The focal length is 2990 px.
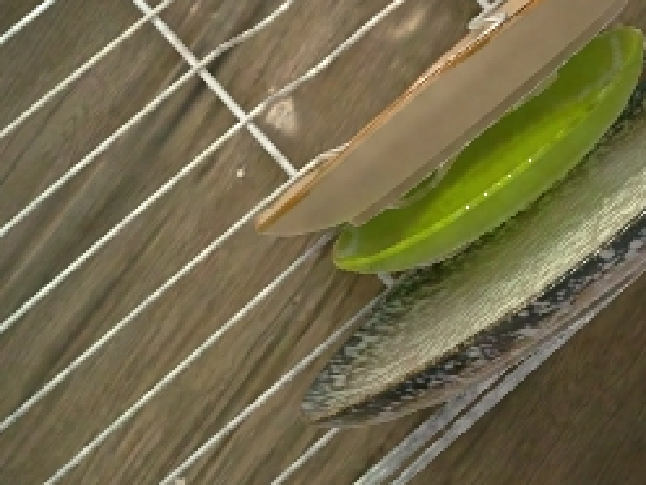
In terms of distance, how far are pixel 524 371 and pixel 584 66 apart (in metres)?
0.14

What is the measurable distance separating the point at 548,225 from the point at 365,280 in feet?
0.33

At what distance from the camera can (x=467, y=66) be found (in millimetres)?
1060

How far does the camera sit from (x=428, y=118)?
1.07 meters

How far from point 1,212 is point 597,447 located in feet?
0.87

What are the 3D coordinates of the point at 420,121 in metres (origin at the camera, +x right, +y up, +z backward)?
(0.035, 0.043, -1.070)

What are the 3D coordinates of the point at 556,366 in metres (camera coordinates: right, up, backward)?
(0.097, -0.052, -1.246)

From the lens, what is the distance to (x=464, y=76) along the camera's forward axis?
106.3cm

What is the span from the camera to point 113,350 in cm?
123.2

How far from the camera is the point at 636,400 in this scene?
1.25 meters

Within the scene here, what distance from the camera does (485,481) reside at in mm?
1234

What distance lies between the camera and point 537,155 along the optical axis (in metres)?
1.11

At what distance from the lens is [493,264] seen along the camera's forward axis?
119.5 cm
